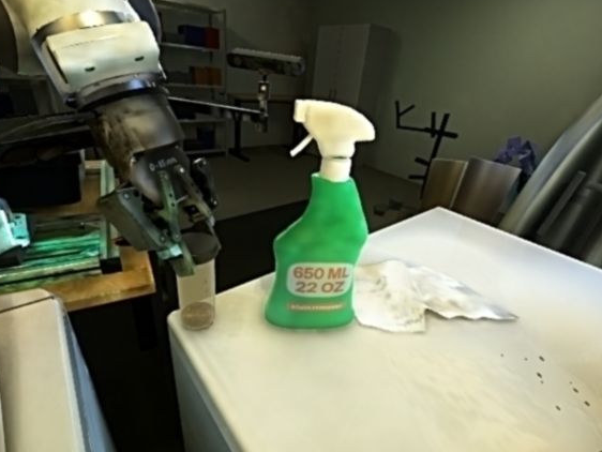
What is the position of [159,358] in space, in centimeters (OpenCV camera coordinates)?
(-65.5, 60.6, 135.3)

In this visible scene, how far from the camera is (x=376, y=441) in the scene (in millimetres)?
271

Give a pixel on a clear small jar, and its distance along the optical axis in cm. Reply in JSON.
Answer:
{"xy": [191, 307], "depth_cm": 33.4}

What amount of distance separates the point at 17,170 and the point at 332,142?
856mm

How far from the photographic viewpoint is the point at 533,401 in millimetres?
328

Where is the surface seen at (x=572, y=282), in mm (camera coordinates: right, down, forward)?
(491, 102, 555)

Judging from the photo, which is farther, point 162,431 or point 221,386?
point 162,431

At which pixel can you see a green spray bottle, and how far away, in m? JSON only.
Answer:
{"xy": [317, 286], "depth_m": 0.354}

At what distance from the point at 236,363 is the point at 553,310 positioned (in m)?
0.49

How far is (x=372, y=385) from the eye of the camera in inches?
12.67

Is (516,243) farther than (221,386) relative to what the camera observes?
Yes

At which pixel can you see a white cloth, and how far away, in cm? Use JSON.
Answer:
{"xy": [376, 290], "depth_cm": 45.3}

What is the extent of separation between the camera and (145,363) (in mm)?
1322

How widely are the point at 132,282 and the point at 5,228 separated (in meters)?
0.26

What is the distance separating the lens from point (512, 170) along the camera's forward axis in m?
0.91

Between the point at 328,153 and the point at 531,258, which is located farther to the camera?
the point at 531,258

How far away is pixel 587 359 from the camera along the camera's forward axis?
391 mm

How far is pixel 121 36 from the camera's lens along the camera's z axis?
0.20 meters

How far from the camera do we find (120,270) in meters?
0.67

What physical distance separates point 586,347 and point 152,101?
0.60m
